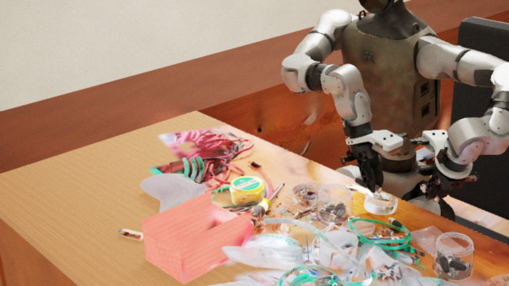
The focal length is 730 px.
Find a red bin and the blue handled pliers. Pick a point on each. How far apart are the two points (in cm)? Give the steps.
Red bin: at (181, 253), depth ≈ 127.7 cm
Blue handled pliers: at (412, 260), depth ≈ 133.3 cm
Difference in the image plane ≈ 41.5 cm
Depth difference = 133.3 - 127.7 = 5.6 cm
Distance = √(difference in the image plane² + depth difference²) = √(41.5² + 5.6²) = 41.9 cm
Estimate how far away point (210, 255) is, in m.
1.328
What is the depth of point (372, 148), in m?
1.421
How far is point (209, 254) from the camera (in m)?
1.327
